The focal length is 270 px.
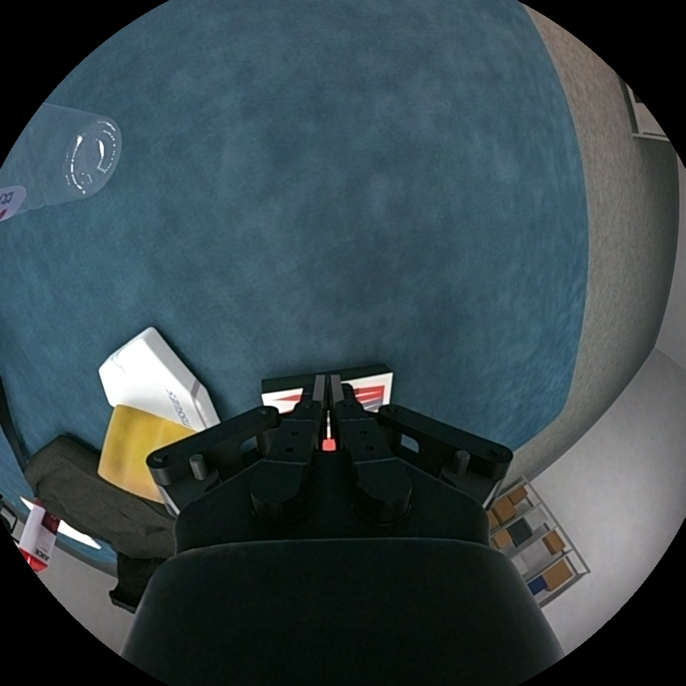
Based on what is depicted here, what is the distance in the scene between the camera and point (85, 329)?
0.444 feet

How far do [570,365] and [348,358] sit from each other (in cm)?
36.5

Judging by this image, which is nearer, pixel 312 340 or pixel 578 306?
pixel 312 340

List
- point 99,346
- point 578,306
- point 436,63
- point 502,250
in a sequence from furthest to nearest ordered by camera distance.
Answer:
point 578,306 > point 502,250 > point 99,346 > point 436,63

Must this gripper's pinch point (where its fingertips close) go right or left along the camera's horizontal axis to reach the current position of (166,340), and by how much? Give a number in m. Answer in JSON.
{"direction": "left", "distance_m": 0.117}

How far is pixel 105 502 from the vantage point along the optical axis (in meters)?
0.187

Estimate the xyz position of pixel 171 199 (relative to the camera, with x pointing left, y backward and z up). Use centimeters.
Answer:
(10.2, -11.9, 8.6)

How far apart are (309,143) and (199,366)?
0.547 ft

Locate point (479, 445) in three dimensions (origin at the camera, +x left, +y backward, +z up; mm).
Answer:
(-47, -79, -36)

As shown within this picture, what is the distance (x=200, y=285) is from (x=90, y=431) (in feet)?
0.713

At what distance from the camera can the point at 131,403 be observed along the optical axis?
0.492ft

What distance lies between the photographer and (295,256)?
0.156m

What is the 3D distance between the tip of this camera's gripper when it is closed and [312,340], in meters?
0.049

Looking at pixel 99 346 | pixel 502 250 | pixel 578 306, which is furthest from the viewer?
pixel 578 306

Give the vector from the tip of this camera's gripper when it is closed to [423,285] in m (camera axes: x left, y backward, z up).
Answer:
(-0.068, -0.034, 0.072)

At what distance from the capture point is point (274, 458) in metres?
0.068

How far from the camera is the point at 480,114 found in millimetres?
125

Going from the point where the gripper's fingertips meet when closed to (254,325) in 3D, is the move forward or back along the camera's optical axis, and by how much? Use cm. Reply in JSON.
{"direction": "forward", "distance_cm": 2.0}

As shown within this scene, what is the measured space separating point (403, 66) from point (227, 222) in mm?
159

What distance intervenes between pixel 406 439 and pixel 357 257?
20.0cm

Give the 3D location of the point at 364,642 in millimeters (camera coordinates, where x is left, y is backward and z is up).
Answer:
(-2, -12, -25)

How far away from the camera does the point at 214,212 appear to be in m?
0.131

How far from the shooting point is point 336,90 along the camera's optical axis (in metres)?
0.108

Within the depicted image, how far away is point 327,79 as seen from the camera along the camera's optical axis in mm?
103

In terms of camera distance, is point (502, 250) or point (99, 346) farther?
point (502, 250)

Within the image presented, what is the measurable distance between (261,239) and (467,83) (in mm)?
193

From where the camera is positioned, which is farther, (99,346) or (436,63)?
(99,346)
